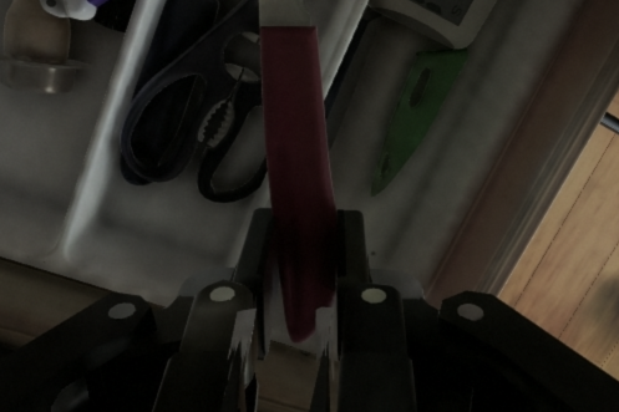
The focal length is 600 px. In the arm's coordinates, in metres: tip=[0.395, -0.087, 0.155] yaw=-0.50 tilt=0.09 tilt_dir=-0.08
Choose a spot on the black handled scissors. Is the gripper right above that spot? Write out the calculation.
Black handled scissors: pixel (244, 15)
Spot straight below the gripper: (296, 88)
Offset right in the picture ≈ -0.024 m
Offset up in the picture ≈ 0.043 m
Picture right, in the arm's axes = (cos(yaw), sin(yaw)) = (cos(-0.50), sin(-0.50)) = (0.878, -0.479)
Picture up, in the arm's axes = (-sin(yaw), cos(yaw)) = (0.479, 0.878)
Move = offset right × picture right + offset up × picture up = -0.024 × (0.878, -0.479) + 0.043 × (0.479, 0.878) = (0.000, 0.049) m
Target = tip + move = (0.395, -0.087) + (0.000, 0.049) = (0.395, -0.038) m
Length of the move = √(0.000² + 0.049²) = 0.049 m
Lined up (within 0.02 m)? 0.049 ≥ 0.02, so no
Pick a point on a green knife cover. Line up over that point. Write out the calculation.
Green knife cover: pixel (404, 123)
Spot straight below the gripper: (296, 88)
Offset right in the picture ≈ 0.062 m
Offset up in the picture ≈ -0.021 m
Picture right, in the arm's axes = (cos(yaw), sin(yaw)) = (cos(-0.50), sin(-0.50)) = (0.878, -0.479)
Picture up, in the arm's axes = (-sin(yaw), cos(yaw)) = (0.479, 0.878)
Move = offset right × picture right + offset up × picture up = 0.062 × (0.878, -0.479) + (-0.021) × (0.479, 0.878) = (0.044, -0.048) m
Target = tip + move = (0.395, -0.087) + (0.044, -0.048) = (0.439, -0.135) m
Length of the move = √(0.044² + (-0.048)²) = 0.065 m
Already lined up (within 0.02 m)? 0.065 ≥ 0.02, so no
